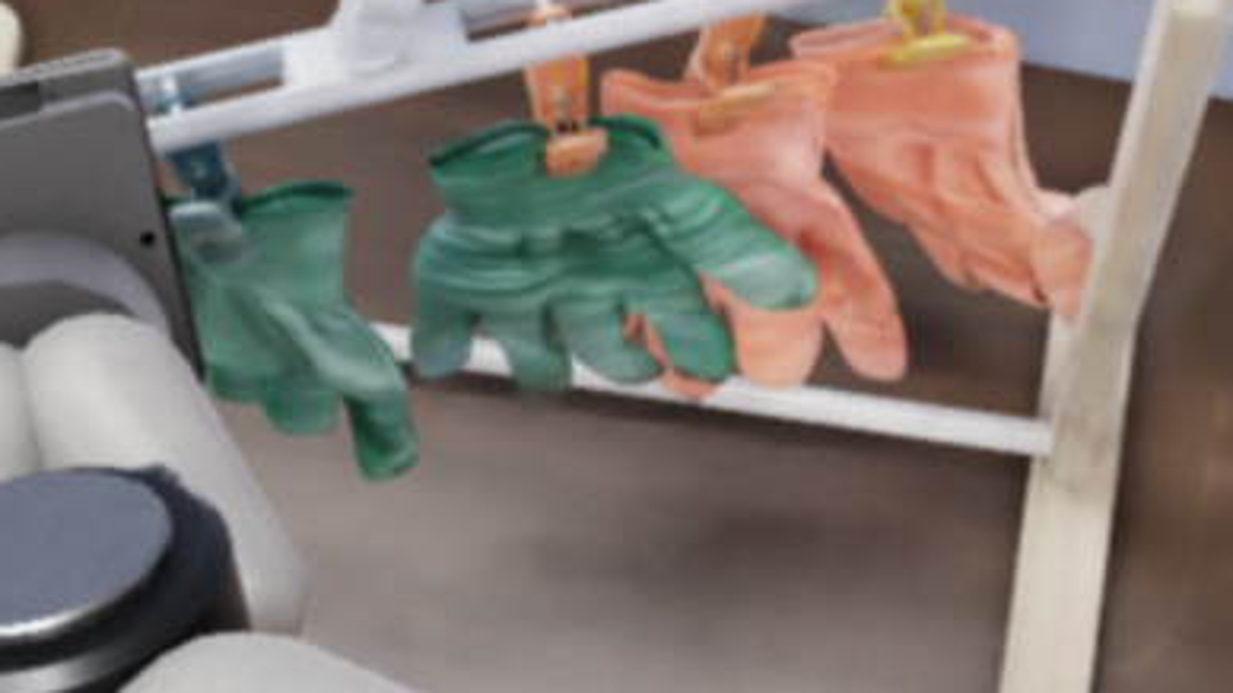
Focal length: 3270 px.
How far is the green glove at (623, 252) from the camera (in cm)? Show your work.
Real size ≈ 11.2 cm
Edge pixels: (413, 266), (790, 242)
Apparent size = sqrt((790 - 413)^2 + (266 - 242)^2) = 378 px
Distance from the camera = focal length * real size / apparent size = 3270 * 11.2 / 378 = 96.9 cm
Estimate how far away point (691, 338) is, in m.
1.03
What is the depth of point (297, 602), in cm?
59.8
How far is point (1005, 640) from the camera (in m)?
1.14
